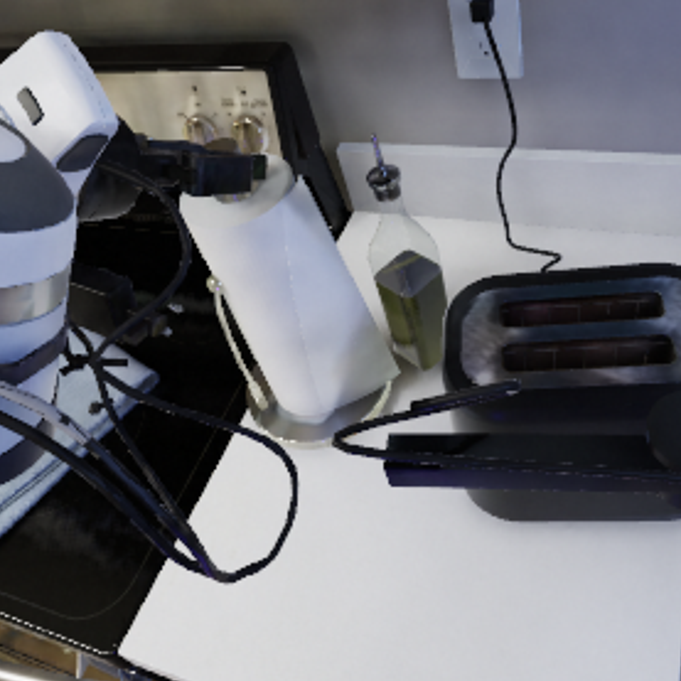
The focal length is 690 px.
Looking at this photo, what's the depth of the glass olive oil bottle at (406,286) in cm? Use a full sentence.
The distance from the camera to the glass olive oil bottle at (406,286) is 69.2 cm.

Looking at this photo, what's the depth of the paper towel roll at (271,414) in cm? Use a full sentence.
The distance from the camera to the paper towel roll at (271,414) is 79.8 cm.

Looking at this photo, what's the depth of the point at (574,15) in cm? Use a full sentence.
The distance from the camera to the point at (574,15) is 69.8 cm.

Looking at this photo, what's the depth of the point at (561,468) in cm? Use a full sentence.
The distance from the camera to the point at (561,468) is 28.5 cm.

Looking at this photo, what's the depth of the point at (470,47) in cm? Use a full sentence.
The distance from the camera to the point at (470,47) is 76.5 cm.

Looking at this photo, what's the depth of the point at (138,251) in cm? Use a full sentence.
The distance from the camera to the point at (138,251) is 107.9 cm.

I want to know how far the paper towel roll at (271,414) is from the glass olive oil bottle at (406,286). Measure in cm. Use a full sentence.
Taking depth into account, the paper towel roll at (271,414) and the glass olive oil bottle at (406,286) are 22.5 cm apart.

